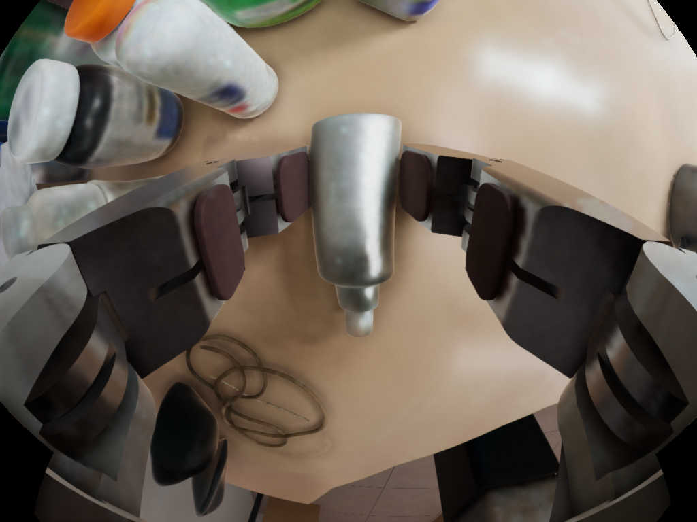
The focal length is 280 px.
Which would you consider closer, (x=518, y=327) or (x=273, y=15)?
(x=518, y=327)

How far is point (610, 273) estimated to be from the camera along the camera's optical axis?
3.6 centimetres

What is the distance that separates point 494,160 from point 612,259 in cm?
6.5

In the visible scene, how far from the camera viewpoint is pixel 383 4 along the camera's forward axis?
11.4 cm

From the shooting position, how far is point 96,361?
28 millimetres

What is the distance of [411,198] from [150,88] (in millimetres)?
158

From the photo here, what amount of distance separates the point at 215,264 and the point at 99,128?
10.5 centimetres

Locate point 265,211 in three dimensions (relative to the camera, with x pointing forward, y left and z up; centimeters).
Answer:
(10.9, 3.4, 2.0)

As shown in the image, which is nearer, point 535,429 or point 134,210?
point 134,210

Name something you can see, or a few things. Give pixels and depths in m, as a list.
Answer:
- white rounded cylinder (152, 30): 0.049 m
- silver canister (341, 184): 0.121 m

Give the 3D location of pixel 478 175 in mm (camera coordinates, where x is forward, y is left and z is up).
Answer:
(86, -45, 29)

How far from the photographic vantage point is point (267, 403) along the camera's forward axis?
0.711 ft

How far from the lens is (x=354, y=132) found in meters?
0.112

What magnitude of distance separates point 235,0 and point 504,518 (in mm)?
490

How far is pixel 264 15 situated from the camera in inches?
4.48

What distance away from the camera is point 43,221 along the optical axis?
5.5 cm

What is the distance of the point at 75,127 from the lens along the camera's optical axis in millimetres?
70

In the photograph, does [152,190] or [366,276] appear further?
[366,276]
